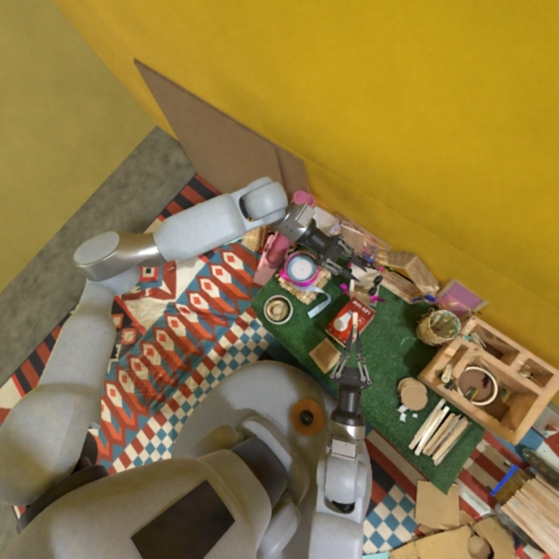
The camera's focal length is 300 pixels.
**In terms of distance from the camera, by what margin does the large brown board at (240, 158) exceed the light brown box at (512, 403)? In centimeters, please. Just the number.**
27.9

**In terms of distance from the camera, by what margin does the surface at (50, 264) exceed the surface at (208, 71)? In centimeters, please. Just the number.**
98.2

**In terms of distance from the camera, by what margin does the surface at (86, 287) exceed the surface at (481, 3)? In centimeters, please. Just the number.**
35.2

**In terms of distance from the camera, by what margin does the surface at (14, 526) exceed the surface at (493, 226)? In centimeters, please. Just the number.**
84.8

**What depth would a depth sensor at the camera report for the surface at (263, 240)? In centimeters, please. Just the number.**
132.1

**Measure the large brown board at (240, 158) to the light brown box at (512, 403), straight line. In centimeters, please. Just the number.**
101.7

